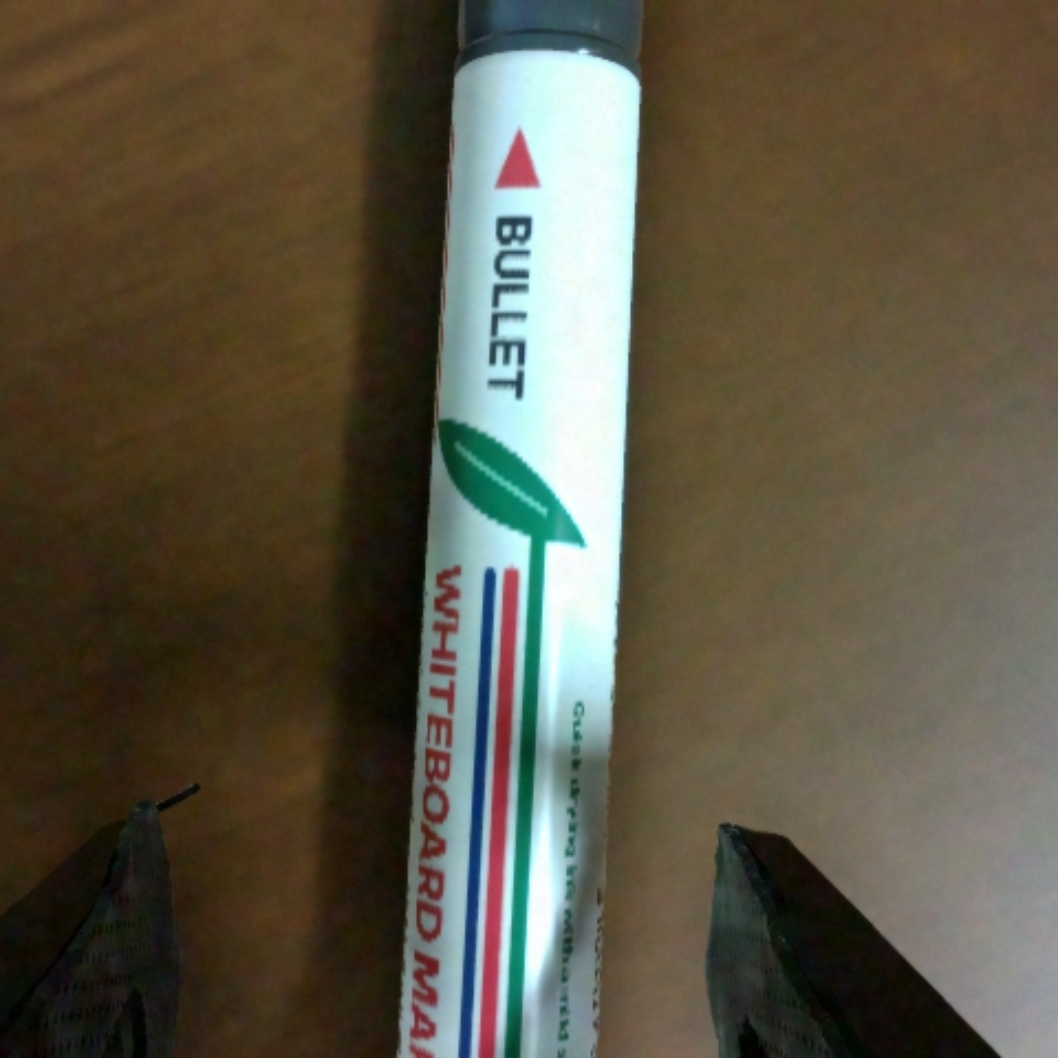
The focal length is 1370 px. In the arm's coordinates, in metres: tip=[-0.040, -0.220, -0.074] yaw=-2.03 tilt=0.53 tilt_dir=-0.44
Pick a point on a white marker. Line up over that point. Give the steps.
White marker: at (536, 792)
Going straight down, the gripper lands at: (453, 881)
Error right in the image ~ 0.006 m
Error up in the image ~ 0.006 m
Image right, in the arm's axes = (cos(yaw), sin(yaw)) = (cos(-2.03), sin(-2.03)) = (-0.443, -0.896)
Image up, in the arm's axes = (-sin(yaw), cos(yaw)) = (0.896, -0.443)
Move = error right * image right + error up * image up = 0.006 * (-0.443, -0.896) + 0.006 * (0.896, -0.443) = (0.003, -0.008) m
Target = tip + move = (-0.040, -0.220) + (0.003, -0.008) = (-0.037, -0.228) m
Distance to move = sqrt(0.003**2 + (-0.008)**2) = 0.009 m
Already lined up (within 0.02 m)? 0.009 < 0.02, so yes
